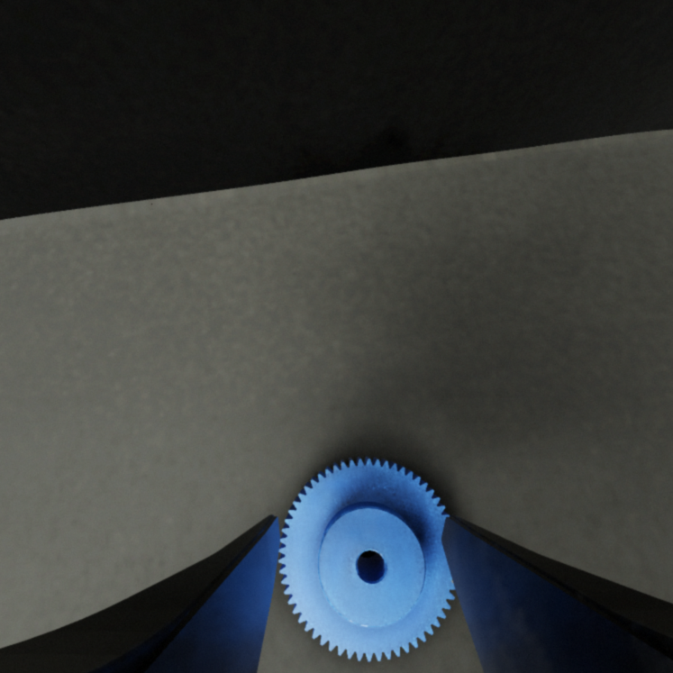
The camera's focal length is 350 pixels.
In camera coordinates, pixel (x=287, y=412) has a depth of 14.2cm.
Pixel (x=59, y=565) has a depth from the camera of 12.7cm.
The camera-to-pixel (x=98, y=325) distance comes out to 15.2cm.
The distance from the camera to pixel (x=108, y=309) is 15.4cm.
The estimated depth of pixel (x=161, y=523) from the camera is 13.1cm.
